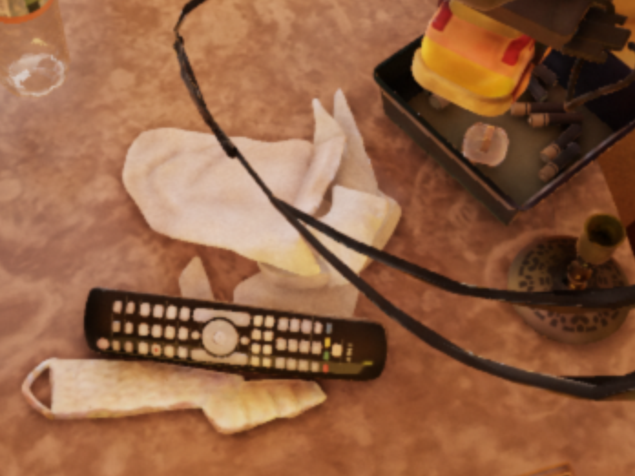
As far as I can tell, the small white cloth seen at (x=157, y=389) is 0.751 metres from the camera.
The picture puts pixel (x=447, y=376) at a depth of 0.783 metres.
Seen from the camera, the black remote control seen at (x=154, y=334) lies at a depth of 0.744 metres.
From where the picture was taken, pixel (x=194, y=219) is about 0.774 metres away.
